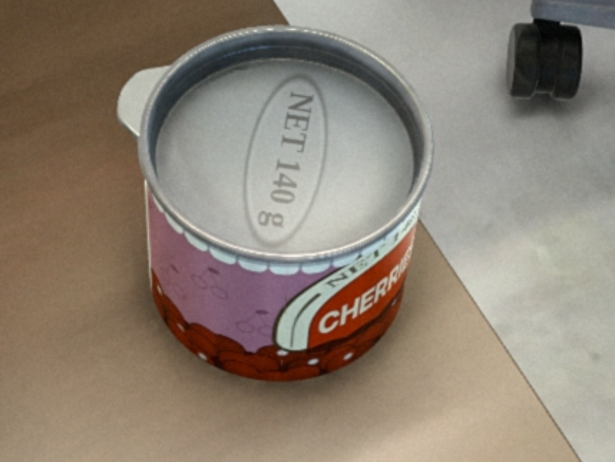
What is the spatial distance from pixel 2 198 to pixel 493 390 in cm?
13.3

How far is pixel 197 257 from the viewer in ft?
1.23

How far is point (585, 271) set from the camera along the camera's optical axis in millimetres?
1278

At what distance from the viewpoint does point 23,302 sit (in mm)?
418

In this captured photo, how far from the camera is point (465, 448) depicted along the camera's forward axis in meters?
0.40

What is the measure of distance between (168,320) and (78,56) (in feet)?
0.29

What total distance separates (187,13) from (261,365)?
0.12m

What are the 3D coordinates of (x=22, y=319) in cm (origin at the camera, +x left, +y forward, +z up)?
(6.8, 41.5, -2.1)

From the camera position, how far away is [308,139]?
39.0 centimetres

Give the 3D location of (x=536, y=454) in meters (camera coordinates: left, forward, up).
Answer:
(-0.055, 0.401, -0.053)

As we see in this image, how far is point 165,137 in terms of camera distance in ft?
1.27

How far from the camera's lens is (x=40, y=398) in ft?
1.32

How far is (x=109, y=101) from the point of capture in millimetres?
454

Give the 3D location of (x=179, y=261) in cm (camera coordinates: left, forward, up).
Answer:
(2.8, 38.2, -0.7)

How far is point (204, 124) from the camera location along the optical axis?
1.282ft

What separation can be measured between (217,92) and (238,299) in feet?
0.17
